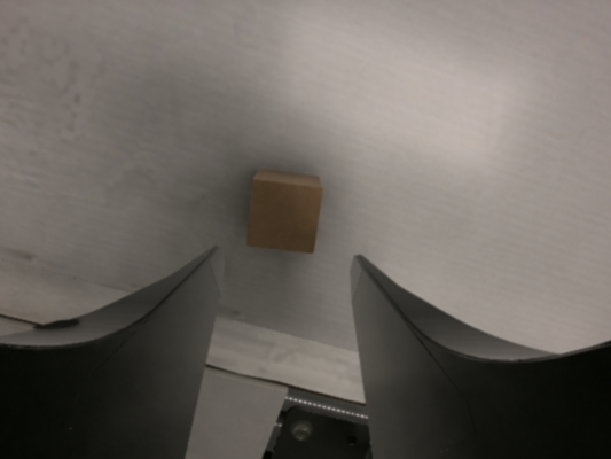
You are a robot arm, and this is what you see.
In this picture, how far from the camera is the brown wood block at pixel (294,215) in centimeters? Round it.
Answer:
16
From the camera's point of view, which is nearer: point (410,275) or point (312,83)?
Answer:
point (312,83)
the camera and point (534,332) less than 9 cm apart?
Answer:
No.
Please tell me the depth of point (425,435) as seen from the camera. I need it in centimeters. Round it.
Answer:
7
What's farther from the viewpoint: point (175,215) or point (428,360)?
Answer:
point (175,215)
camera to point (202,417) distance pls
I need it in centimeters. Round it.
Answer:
21
